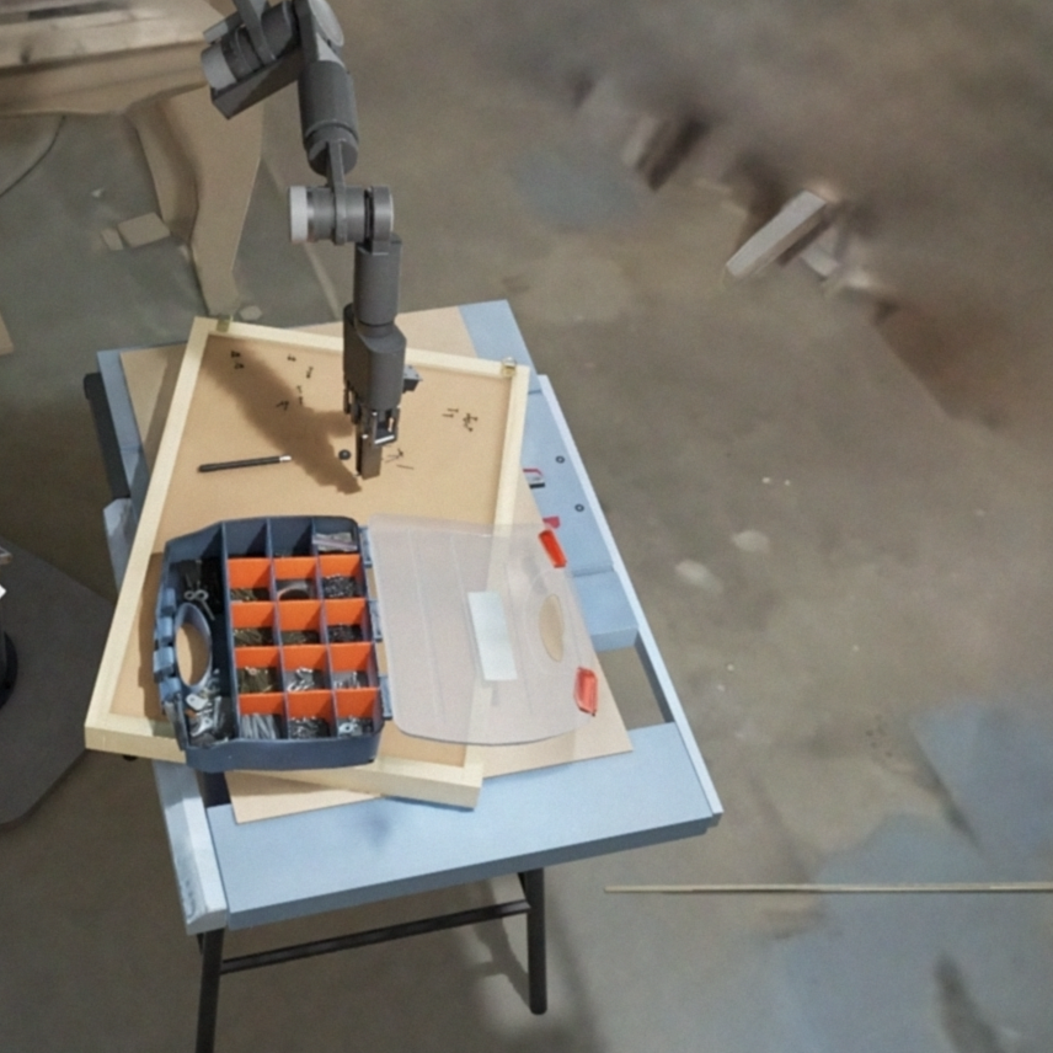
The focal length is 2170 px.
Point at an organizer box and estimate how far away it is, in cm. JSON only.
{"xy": [454, 679], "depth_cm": 226.1}
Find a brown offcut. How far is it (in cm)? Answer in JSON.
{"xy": [118, 101], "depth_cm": 331.5}
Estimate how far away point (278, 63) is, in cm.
234.6
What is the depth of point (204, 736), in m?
2.197
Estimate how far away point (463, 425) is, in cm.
252.6
